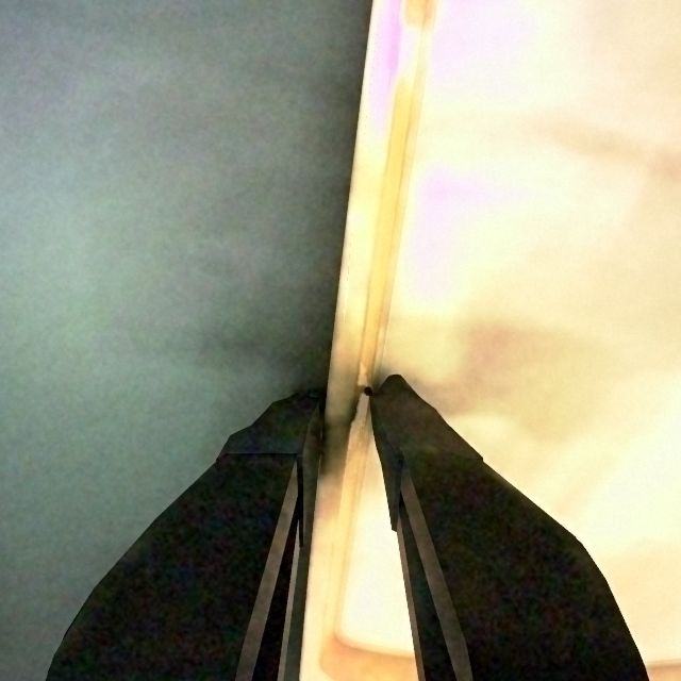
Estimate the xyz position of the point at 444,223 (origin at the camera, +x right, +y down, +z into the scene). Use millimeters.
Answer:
(21, -23, 126)

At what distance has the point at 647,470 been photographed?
160 mm

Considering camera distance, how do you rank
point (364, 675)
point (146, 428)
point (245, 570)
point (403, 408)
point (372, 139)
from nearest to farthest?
point (245, 570)
point (372, 139)
point (403, 408)
point (146, 428)
point (364, 675)

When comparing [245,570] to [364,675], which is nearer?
[245,570]

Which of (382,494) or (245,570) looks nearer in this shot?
(245,570)

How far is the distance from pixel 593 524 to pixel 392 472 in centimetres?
7.8

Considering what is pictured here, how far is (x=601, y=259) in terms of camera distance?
5.12 inches

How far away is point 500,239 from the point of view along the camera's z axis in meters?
0.13

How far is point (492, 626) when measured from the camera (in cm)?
7.5

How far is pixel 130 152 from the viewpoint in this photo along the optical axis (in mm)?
120

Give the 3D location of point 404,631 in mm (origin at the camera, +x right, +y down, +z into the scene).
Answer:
(19, 88, 191)

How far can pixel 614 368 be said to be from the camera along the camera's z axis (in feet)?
0.47

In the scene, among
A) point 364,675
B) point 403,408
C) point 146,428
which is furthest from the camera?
point 364,675

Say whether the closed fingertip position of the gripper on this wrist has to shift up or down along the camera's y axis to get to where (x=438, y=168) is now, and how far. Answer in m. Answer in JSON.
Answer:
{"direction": "up", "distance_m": 0.045}

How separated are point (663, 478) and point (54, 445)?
0.500 feet

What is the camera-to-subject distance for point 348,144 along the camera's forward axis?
12.0 cm

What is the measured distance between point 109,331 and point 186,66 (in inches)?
2.31

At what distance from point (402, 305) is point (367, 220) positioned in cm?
2.6

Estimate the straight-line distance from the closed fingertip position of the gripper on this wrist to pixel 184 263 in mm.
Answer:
46

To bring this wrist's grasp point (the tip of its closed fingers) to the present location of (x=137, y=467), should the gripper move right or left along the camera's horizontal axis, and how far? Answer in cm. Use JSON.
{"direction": "left", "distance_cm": 5.1}

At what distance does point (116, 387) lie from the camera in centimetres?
14.7

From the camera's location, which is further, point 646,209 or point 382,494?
point 382,494

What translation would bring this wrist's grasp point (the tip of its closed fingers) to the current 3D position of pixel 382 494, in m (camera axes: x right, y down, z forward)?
(0.010, 0.026, 0.017)

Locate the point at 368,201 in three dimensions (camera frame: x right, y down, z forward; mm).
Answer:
(5, -25, 113)

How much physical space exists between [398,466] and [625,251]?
6.4cm

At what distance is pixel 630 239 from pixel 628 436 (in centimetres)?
5.2

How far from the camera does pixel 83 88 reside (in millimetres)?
114
